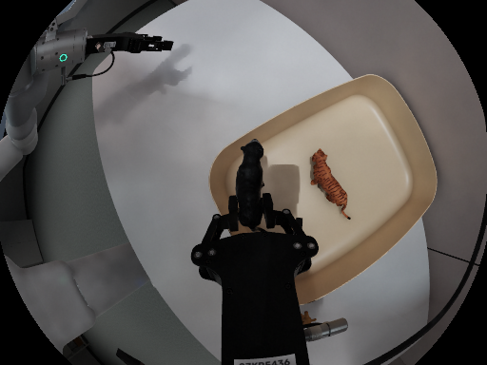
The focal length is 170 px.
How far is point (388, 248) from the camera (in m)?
0.178
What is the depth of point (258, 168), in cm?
16.0
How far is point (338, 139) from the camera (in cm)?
26.6
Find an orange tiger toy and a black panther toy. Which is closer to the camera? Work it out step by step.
Orange tiger toy: pixel (337, 192), depth ≈ 21.5 cm
Black panther toy: pixel (246, 193), depth ≈ 15.2 cm
Compare the depths: 15.2 < 21.5
Closer to the camera: black panther toy
